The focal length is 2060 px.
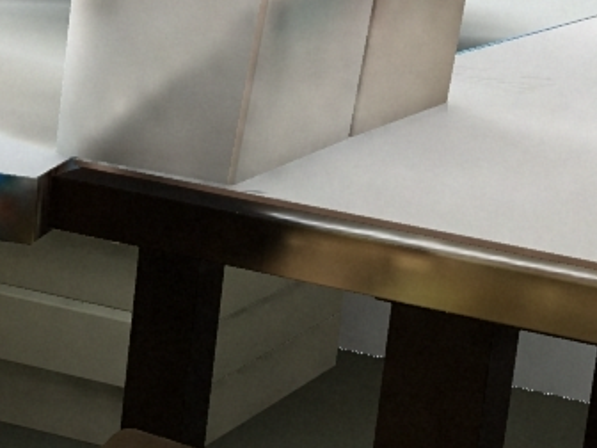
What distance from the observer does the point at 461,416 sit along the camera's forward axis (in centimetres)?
113.1

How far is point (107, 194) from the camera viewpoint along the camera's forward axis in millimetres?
792

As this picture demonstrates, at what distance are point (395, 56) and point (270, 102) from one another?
167 millimetres

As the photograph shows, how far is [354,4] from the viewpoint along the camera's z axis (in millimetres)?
897

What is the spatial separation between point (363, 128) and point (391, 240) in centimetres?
20.4

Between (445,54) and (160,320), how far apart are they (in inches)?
32.38

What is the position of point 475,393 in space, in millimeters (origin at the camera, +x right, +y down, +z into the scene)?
(96, 93, 1125)

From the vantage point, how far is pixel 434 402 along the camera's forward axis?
113.5cm

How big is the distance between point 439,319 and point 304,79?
30.2cm

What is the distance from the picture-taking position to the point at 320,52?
0.87m

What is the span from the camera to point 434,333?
1129mm

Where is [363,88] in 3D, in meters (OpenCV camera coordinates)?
(0.030, -0.062, 0.941)

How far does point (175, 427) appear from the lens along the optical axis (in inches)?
72.73

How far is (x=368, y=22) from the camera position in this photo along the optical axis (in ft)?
3.03

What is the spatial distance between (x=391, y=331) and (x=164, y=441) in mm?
310

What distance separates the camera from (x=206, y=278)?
183.5 cm

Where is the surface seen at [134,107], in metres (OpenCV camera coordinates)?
(-0.064, -0.046, 0.812)
